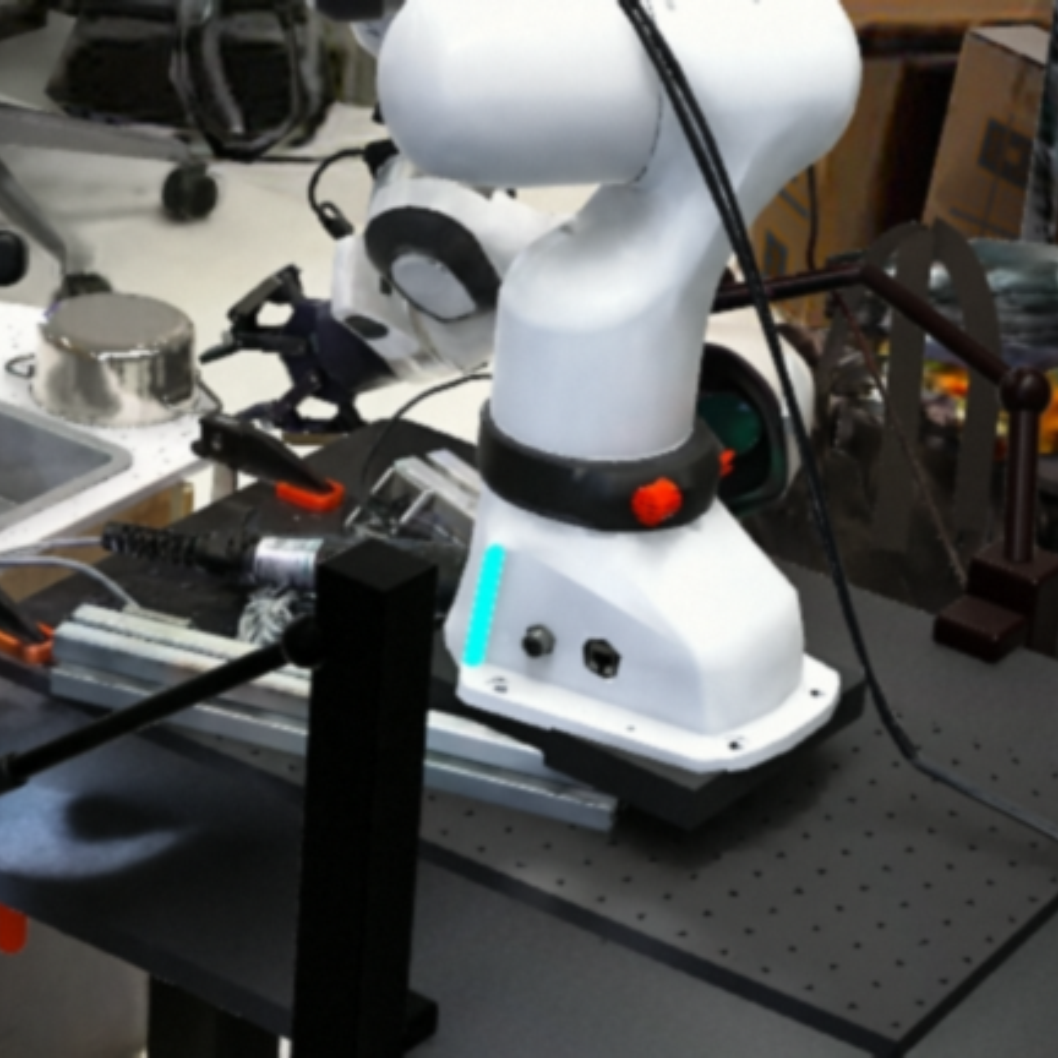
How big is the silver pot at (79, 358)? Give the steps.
Real size ≈ 13.5 cm
Edges: (25, 378), (195, 344)
Apparent size = √((195 − 25)² + (378 − 344)²) = 173 px
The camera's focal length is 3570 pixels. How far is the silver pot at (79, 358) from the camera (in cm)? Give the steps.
Distance from the camera = focal length × real size / apparent size = 3570 × 13.5 / 173 = 278.6 cm
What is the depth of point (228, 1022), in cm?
222.2
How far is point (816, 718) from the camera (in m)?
1.923
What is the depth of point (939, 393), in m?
3.073
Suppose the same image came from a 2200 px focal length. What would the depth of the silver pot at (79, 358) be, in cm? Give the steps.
Distance from the camera = focal length × real size / apparent size = 2200 × 13.5 / 173 = 171.7 cm
